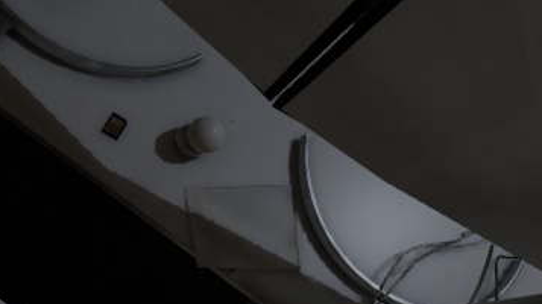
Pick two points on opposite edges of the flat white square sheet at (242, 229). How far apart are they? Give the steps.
Physical size: about 11.1 cm
Edge pixels: (241, 187), (244, 268)
Size in pixels = sqrt((244 - 241)^2 + (268 - 187)^2) = 81 px
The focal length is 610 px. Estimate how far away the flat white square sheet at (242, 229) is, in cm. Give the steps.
Distance from the camera = focal length * physical size / size in pixels = 610 * 11.1 / 81 = 83.6 cm
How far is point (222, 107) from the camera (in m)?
0.869
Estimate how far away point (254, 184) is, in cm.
85.1
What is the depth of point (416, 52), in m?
0.490
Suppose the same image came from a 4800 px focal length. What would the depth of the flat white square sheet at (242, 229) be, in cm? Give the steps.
Distance from the camera = focal length * physical size / size in pixels = 4800 * 11.1 / 81 = 657.8 cm
